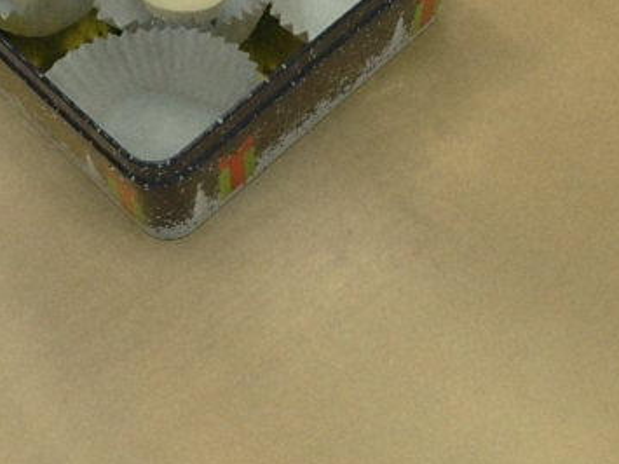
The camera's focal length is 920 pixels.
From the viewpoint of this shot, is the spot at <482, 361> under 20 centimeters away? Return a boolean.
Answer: false
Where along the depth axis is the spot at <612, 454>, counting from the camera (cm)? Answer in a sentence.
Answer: From the lens, the spot at <612, 454> is about 33 centimeters away.
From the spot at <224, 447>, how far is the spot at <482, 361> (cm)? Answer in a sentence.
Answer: Measured in 3D, the distance from the spot at <224, 447> to the spot at <482, 361> is 10 centimeters.
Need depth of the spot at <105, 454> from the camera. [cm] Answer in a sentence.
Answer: The spot at <105, 454> sits 32 centimeters from the camera.
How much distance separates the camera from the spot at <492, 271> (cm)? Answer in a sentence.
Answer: The spot at <492, 271> appears at a camera distance of 35 centimeters.
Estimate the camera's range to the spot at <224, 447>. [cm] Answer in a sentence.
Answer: The estimated depth of the spot at <224, 447> from the camera is 32 centimeters.
